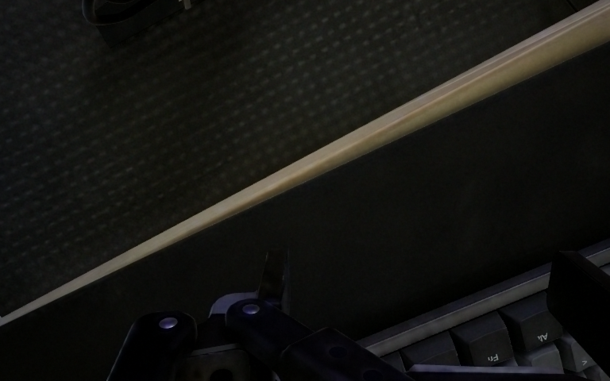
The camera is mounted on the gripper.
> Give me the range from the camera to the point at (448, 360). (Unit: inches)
It's roughly 7.7 inches from the lens.
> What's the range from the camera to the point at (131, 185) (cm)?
Somewhere near 94.1 centimetres.
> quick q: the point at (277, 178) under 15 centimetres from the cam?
no
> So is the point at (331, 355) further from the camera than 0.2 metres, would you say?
no
